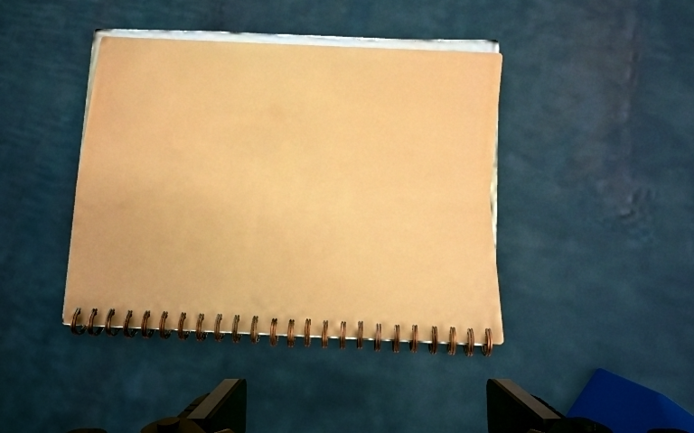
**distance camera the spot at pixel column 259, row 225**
About 18.9 cm.

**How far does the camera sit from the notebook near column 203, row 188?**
About 19.2 cm.

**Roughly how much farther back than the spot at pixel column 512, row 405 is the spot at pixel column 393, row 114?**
About 7.9 cm.

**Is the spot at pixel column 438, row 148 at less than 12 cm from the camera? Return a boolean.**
False

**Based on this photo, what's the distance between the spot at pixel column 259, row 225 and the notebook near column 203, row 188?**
About 3.4 cm.

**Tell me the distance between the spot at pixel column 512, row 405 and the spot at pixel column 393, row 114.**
About 13.6 cm.

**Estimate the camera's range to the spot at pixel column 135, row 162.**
About 19.4 cm.

